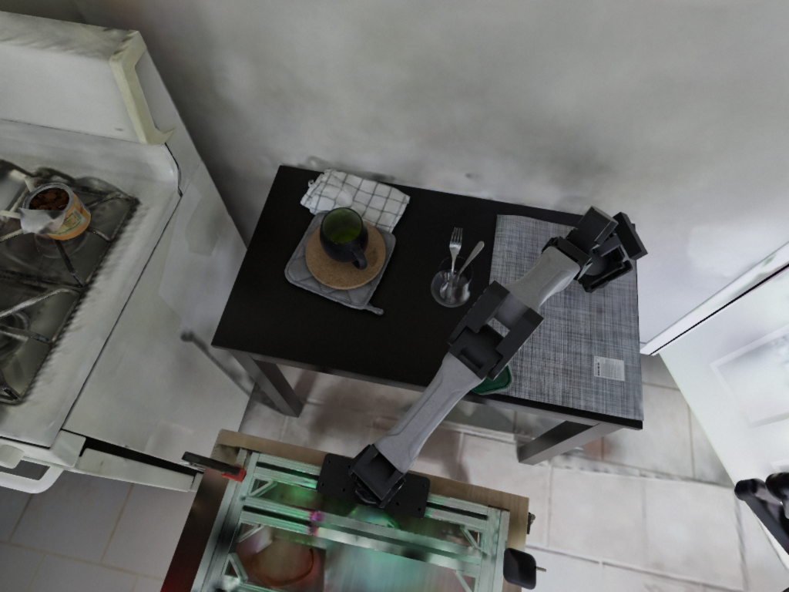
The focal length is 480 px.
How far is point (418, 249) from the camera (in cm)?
111.9
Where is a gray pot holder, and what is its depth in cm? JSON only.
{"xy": [360, 295], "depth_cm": 105.1}
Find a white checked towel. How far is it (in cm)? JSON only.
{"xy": [329, 186], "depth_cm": 113.3}
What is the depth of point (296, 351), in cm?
100.4
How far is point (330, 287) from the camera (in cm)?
105.6
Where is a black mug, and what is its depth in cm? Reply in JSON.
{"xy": [350, 246], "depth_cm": 98.5}
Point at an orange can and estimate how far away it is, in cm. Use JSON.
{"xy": [64, 216], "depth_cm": 83.3}
